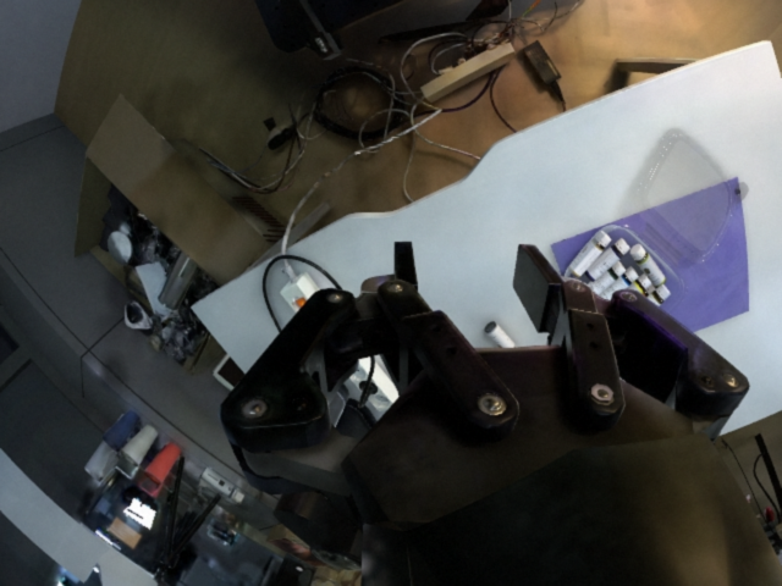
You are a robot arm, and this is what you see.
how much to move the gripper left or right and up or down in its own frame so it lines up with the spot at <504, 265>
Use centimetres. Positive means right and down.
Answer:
(14.4, 18.4)
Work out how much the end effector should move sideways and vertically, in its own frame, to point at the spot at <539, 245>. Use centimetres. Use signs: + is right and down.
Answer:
(19.2, 14.4)
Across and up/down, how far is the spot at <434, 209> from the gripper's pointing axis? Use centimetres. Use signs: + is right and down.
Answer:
(3.4, 10.4)
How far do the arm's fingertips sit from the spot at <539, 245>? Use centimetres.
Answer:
43.4
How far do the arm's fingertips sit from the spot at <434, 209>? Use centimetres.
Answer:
41.6
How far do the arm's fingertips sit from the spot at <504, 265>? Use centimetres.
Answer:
44.4
